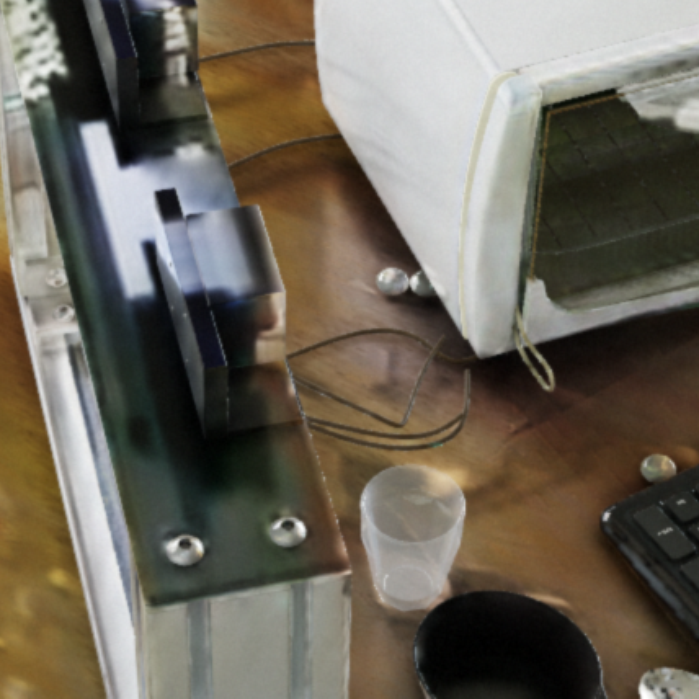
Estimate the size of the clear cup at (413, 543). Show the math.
Real size ≈ 7.3 cm
Edges: (413, 465), (413, 609)
Size in the image = 609 − 465 = 144 px
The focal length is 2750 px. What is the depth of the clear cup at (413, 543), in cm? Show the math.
Depth = focal length × real size ÷ size in the image = 2750 × 7.3 ÷ 144 = 139.4 cm
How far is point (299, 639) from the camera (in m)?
1.091
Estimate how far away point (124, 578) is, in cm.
134.3
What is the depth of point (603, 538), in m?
1.398
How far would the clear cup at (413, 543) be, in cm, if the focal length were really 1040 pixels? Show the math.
Depth = focal length × real size ÷ size in the image = 1040 × 7.3 ÷ 144 = 52.7 cm
